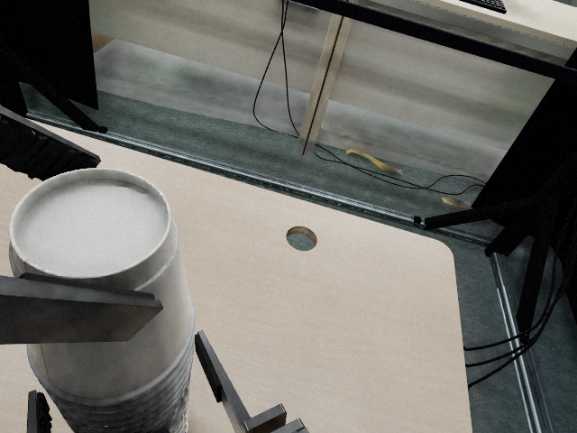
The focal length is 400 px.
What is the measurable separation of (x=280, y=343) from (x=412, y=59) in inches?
55.76

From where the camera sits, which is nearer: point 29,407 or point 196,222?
point 29,407

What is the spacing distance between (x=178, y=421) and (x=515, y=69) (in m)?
1.71

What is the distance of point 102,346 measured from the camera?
171 mm

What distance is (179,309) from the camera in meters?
0.20

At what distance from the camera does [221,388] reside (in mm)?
262

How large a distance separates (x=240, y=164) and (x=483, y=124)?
108.5 cm

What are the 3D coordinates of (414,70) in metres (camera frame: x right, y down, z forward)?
(0.508, -0.587, 1.594)

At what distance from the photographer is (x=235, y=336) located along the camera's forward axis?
48.6cm

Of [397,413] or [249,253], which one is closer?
[397,413]

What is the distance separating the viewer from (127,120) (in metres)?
1.88

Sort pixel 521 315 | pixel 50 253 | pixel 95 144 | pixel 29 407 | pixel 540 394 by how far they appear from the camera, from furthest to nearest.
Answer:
pixel 521 315 > pixel 540 394 > pixel 95 144 > pixel 29 407 > pixel 50 253

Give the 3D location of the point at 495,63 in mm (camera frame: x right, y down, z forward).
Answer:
(799, -590, 1519)

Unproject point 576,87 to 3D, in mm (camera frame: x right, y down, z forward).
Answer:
(975, -435, 1326)

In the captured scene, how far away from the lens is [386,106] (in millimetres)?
1725

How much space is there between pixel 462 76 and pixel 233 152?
1.03m

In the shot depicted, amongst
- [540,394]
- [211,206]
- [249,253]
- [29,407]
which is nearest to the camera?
[29,407]

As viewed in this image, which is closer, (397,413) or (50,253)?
(50,253)

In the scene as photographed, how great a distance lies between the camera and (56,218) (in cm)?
16.6

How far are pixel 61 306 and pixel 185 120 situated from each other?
1.98m

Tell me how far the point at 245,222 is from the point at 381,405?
1.026ft

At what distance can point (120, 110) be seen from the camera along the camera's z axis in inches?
75.70

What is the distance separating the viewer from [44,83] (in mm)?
1597
